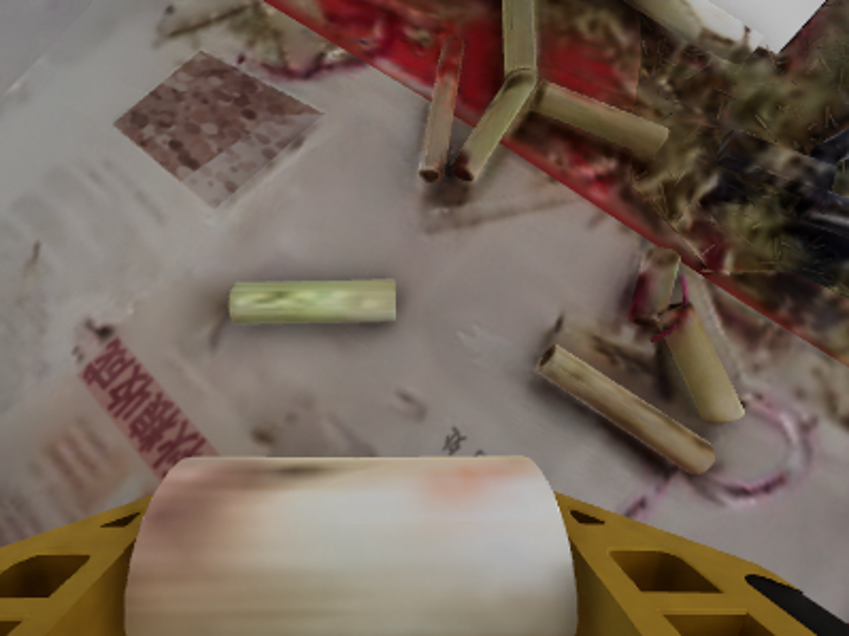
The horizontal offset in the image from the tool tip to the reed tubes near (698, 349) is thirteen centimetres right.
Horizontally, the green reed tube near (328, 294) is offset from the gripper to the left.
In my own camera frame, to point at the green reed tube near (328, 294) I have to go up.
